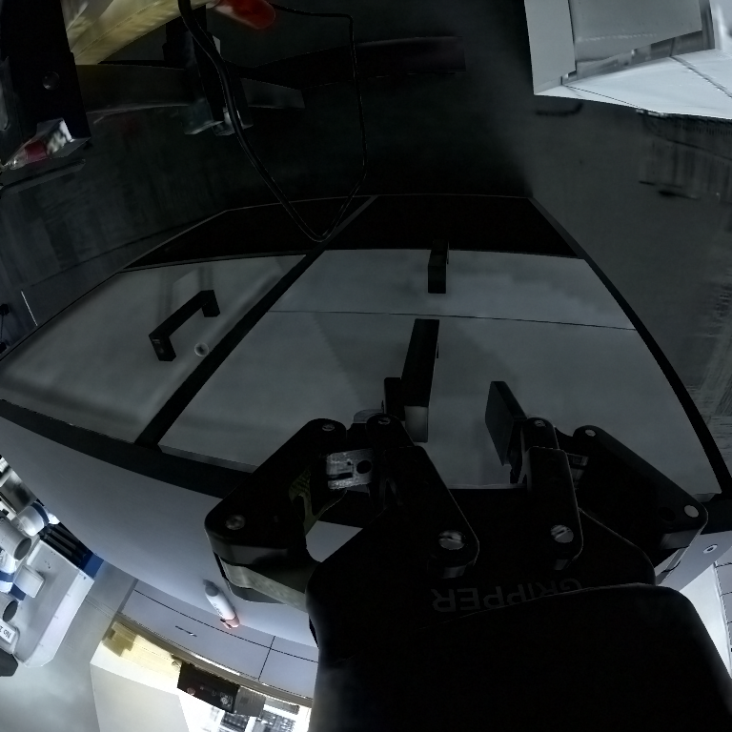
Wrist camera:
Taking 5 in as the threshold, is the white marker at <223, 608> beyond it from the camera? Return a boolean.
true
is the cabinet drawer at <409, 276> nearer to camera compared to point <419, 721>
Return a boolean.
false
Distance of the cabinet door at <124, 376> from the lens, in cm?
26.8 cm
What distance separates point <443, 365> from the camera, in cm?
23.5 cm
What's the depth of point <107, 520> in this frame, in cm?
28.4 cm
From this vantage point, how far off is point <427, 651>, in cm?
3.5 cm
